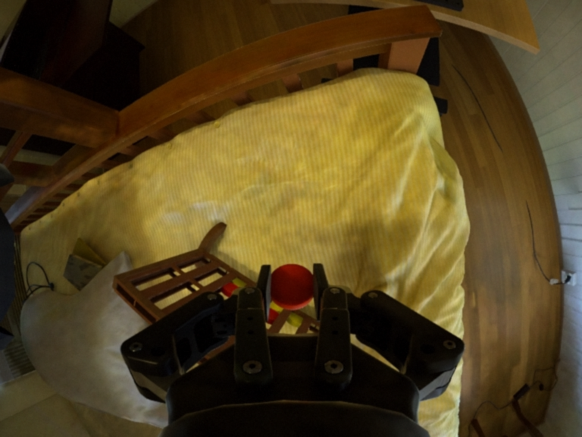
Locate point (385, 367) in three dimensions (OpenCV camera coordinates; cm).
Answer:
(3.3, 5.1, 7.7)

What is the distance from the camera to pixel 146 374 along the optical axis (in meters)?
0.076

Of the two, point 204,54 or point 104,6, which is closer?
point 104,6

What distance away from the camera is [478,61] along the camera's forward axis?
3.335 ft

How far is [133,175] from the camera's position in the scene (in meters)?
0.509

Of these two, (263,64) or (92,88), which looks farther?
(92,88)

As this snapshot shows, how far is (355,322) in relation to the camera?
0.395ft

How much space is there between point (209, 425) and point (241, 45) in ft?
5.582

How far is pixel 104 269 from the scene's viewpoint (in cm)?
50.2

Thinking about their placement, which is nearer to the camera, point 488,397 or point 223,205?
point 223,205

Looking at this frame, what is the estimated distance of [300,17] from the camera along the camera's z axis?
4.076 feet

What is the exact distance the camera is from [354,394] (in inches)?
2.62

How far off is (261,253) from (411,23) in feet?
1.501

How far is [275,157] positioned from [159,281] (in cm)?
36.2

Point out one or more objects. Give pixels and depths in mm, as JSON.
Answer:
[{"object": "brown game rack", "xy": [163, 288], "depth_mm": 284}, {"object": "red circle", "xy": [287, 279], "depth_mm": 172}]

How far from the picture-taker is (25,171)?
0.379m

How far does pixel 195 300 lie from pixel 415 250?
32.6 centimetres

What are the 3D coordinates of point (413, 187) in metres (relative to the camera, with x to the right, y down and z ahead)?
(0.181, -0.045, 0.358)
